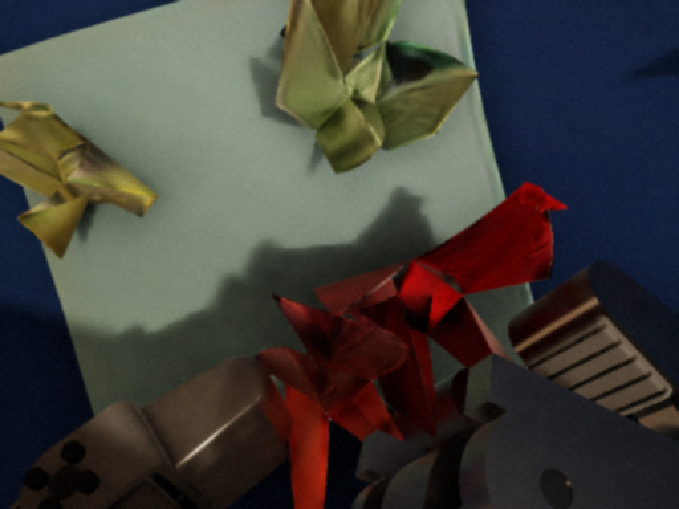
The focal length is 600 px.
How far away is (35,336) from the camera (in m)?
0.194

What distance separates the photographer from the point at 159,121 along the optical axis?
0.179 m

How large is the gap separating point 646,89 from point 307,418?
0.457 feet

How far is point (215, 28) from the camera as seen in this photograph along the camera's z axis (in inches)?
6.76

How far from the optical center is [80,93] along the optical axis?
0.587ft

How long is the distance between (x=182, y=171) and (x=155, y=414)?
8.4 cm

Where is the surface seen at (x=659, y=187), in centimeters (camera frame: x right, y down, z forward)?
(9.8, -2.1, 18.6)

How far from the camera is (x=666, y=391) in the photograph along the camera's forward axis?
0.340 ft

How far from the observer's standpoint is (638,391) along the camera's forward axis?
10.6 cm

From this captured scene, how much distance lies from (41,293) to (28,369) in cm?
2.6

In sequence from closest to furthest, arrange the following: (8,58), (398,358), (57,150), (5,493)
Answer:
(398,358)
(57,150)
(8,58)
(5,493)

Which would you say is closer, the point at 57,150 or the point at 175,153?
the point at 57,150

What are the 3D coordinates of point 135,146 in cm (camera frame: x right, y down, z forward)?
(-6.1, -3.2, 18.1)

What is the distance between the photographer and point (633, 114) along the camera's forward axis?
0.598ft

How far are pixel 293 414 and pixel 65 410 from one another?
0.099 metres

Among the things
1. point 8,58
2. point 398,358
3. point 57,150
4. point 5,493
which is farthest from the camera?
point 5,493

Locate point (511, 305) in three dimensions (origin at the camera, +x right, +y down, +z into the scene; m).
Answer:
(0.051, 0.015, 0.180)

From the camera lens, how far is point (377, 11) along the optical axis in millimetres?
139

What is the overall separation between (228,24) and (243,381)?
10.5 centimetres

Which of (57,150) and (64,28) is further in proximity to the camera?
(64,28)

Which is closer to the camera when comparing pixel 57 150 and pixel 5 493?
pixel 57 150

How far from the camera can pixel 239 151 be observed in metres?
0.178

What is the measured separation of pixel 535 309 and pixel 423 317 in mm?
23
